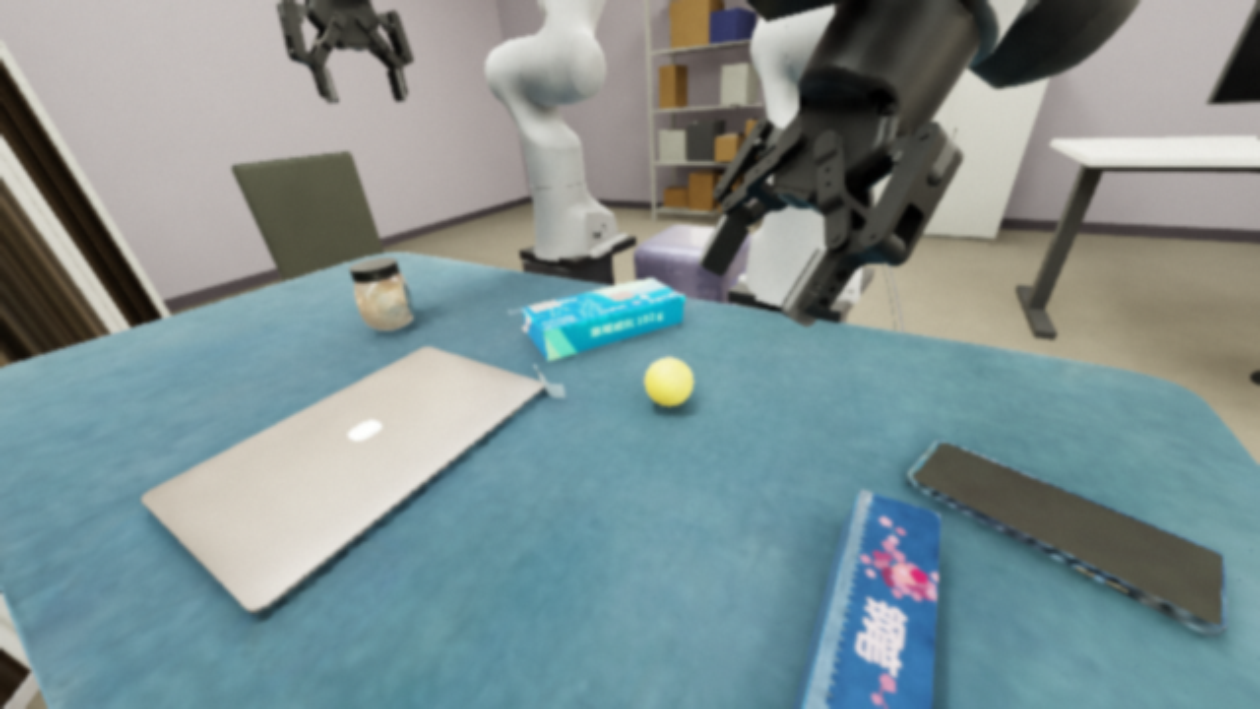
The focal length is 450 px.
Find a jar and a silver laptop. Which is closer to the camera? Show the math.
Jar: pixel (396, 296), depth: about 66.2 cm
Silver laptop: pixel (266, 538), depth: about 34.5 cm
Comparison: 34.5 < 66.2
Answer: silver laptop
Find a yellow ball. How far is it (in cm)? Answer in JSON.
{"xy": [678, 379], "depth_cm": 45.2}
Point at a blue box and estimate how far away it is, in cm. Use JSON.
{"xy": [888, 627], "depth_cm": 23.8}
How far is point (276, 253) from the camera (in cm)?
141.4
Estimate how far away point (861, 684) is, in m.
0.216
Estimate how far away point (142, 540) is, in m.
0.365
